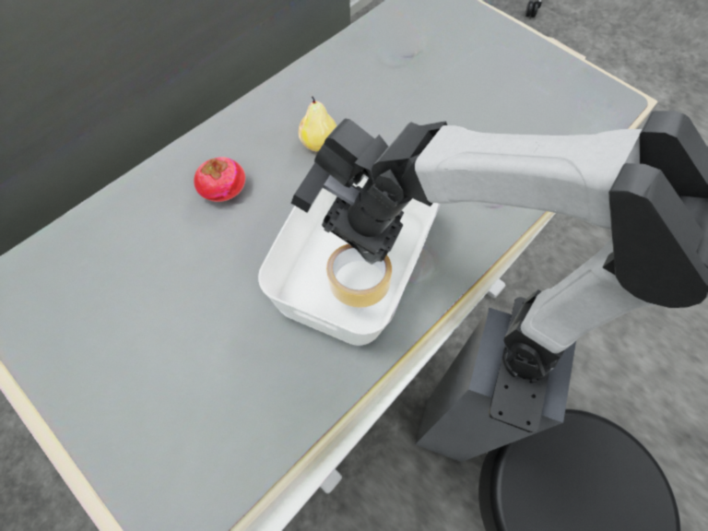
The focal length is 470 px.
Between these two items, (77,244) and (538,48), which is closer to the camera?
(77,244)

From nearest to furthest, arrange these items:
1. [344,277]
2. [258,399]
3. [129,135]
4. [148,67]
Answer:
[258,399], [344,277], [148,67], [129,135]

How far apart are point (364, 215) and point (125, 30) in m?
1.24

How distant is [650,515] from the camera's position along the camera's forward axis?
110.8 cm

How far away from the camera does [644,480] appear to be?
3.747 feet

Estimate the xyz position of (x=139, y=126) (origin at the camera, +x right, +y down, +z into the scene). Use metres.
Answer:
(-0.752, -0.487, 1.642)

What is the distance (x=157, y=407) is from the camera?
69.3 centimetres

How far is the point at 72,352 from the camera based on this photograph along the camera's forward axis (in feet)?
2.40

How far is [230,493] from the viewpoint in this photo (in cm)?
64.0

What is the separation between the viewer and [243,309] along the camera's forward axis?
76.1cm

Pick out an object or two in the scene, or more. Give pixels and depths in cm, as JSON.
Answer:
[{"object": "red persimmon", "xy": [216, 182], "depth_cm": 80.4}, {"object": "yellow tape", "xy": [375, 296], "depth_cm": 68.7}]

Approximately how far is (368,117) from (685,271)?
27.95 inches

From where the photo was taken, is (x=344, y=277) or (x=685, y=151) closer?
(x=685, y=151)

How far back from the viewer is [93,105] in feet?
4.81

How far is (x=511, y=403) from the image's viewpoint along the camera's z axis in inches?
26.72

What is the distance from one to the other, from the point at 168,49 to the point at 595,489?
1780 millimetres

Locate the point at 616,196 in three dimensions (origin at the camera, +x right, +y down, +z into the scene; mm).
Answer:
(181, -47, 323)

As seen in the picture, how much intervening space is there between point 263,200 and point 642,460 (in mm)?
1111
